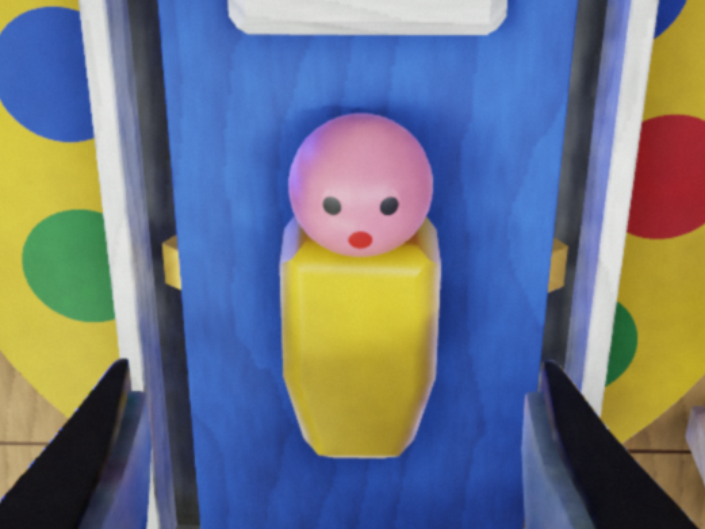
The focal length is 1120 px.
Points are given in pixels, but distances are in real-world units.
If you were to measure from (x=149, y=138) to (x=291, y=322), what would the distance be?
0.114 ft

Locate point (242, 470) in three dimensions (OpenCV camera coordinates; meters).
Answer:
(-0.015, 0.028, 0.154)

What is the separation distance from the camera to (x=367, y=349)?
12.7 cm

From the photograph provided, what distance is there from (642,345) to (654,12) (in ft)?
0.23

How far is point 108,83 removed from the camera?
0.422 feet

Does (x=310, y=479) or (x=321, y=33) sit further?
(x=310, y=479)

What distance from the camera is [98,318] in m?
0.18

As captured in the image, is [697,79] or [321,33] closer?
[321,33]

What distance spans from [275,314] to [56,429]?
0.07 m

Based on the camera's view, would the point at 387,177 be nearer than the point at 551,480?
No

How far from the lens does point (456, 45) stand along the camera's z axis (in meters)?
0.12

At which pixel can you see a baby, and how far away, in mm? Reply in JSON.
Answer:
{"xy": [344, 241], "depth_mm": 120}

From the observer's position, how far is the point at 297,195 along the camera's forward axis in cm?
12.0

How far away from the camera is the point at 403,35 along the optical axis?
0.409 ft

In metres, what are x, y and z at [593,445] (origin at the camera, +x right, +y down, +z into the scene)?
(0.021, 0.016, 0.099)

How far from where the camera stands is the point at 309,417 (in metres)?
0.13

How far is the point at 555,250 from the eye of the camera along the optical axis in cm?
13.9

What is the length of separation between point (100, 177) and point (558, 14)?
2.22 inches
